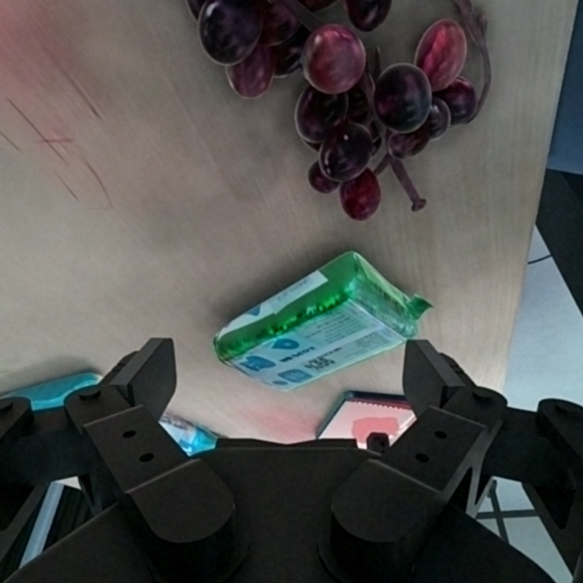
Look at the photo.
the green wipes pack near (348, 301) camera depth: 210 millimetres.
camera distance difference pixel (396, 340) vs pixel (180, 74): 79 millimetres.
farther from lens, pixel (202, 430) or pixel (264, 458): Pixel (202, 430).
pixel (447, 492) observed depth: 66 millimetres.
depth of pixel (287, 348): 245 millimetres.
